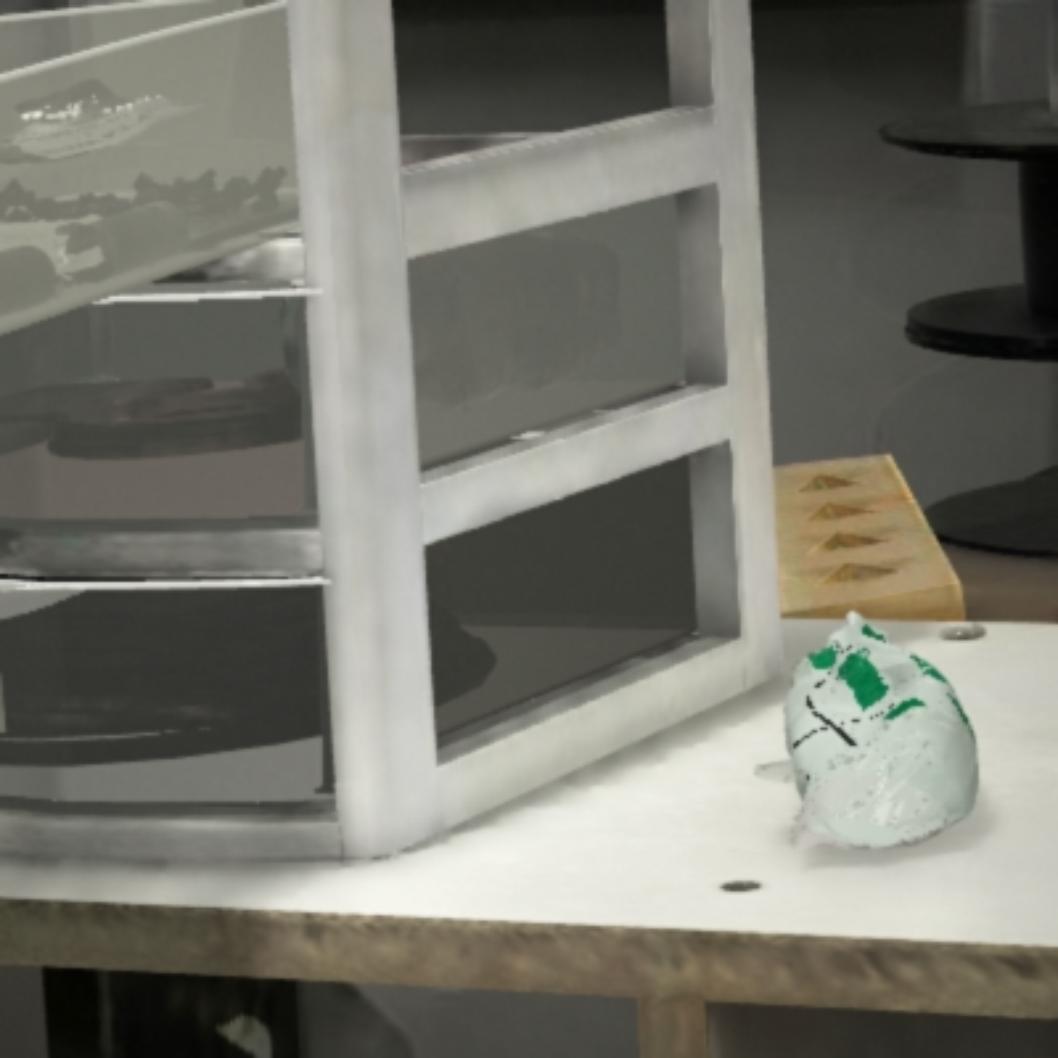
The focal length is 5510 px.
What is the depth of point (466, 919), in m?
0.964
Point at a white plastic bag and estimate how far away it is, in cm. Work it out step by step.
Pixel: (911, 736)
Opposite edges: (778, 782), (954, 691)
Span in the image = sqrt((954 - 778)^2 + (782 - 691)^2) = 198 px
Actual span ≈ 3.8 cm
Depth = focal length * actual span / span in the image = 5510 * 3.8 / 198 = 105.7 cm
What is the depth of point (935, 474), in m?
2.106
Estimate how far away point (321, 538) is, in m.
1.008
